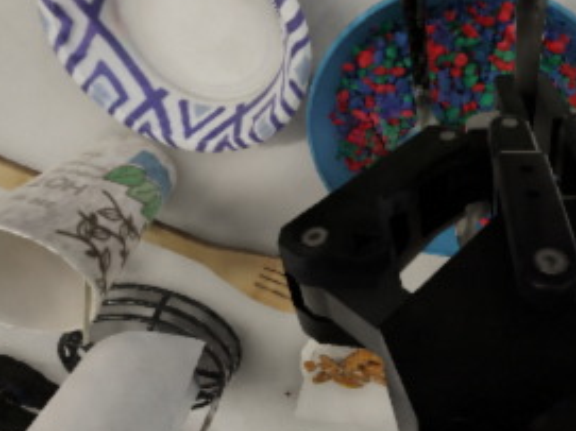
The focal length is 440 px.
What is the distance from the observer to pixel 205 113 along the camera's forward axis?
0.323 metres

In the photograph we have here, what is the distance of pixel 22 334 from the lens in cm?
59.6

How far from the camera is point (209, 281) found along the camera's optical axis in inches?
18.42

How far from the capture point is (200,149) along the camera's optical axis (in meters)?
0.319

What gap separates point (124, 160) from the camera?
1.153 ft

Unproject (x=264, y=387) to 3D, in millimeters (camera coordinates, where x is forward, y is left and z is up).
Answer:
(568, 8, -181)

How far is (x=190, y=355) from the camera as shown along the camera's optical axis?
0.463 m

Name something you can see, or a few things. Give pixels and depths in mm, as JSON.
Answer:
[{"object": "cup", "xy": [79, 230], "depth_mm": 303}, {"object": "black wire rack", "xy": [207, 395], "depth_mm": 532}]

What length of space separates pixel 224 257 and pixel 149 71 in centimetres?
17.0

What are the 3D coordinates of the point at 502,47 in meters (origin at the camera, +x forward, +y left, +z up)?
(0.200, -0.113, 0.089)

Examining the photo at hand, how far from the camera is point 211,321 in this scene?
1.668 ft

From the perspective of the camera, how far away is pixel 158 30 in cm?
30.7
